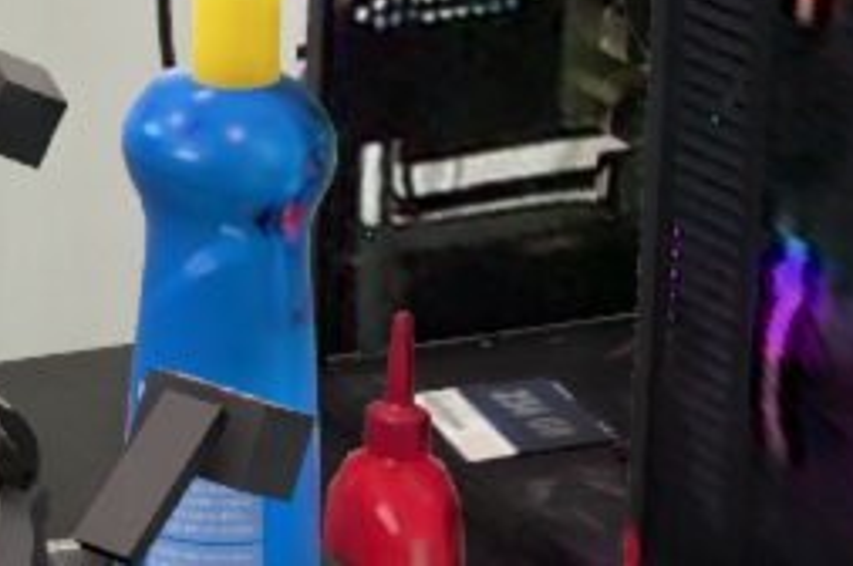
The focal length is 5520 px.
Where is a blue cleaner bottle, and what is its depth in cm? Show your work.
Position in the image: (220, 274)
Edge pixels: (142, 209), (316, 207)
Span in the image = sqrt((316 - 142)**2 + (209 - 207)**2) = 174 px
Actual span ~ 5.3 cm
Distance = focal length * actual span / span in the image = 5520 * 5.3 / 174 = 168.1 cm
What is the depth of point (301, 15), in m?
1.990
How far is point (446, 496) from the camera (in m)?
1.734
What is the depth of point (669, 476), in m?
1.773
